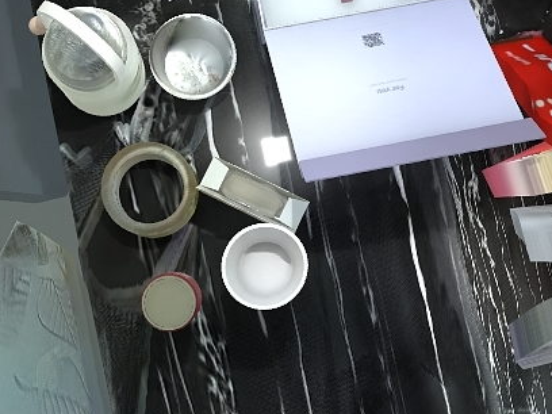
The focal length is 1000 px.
### Checking: how far is the pale grey block at 541,236 from my camera right now, in mm?
around 919 mm

### I want to know how far the spot at 18,338 is from the camera. Measure in mm.
around 999 mm

### Work out how far the lilac gift box at 451,83 is from the camera's viewpoint. Measure in mm.
around 1011 mm

### Work out how far the spot at 263,278 is from the camera's viewpoint. Measure in mm.
around 1014 mm

### How far do you reckon the lilac gift box at 451,83 is from the pale grey block at 541,236, in mm?
around 190 mm

### What's the depth of the spot at 317,91 in this frame, in mm?
around 1022 mm

### Which one is deeper in the image, the spot at 548,340 or the spot at 7,29?
the spot at 7,29

### Distance of the spot at 23,149 from the lens, in mm?
around 1342 mm

